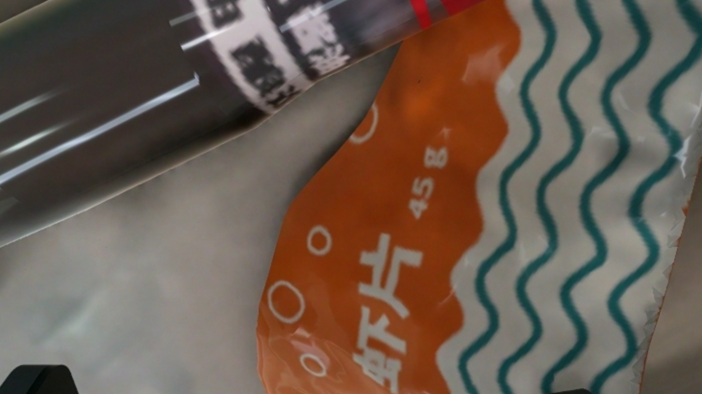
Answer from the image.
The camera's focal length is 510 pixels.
| larger camera distance the spot at pixel (x=14, y=157) or the spot at pixel (x=274, y=364) | spot at pixel (x=274, y=364) |
| the spot at pixel (x=488, y=82) camera range (inches) | 3.7 |
| the spot at pixel (x=237, y=269) depth (inches) | 5.4 |
| the spot at pixel (x=254, y=391) depth from viewpoint (inches) | 6.3 |
| depth at the spot at pixel (x=267, y=359) (inches) | 5.1 |
| the spot at pixel (x=358, y=293) depth (inches) | 4.3 |
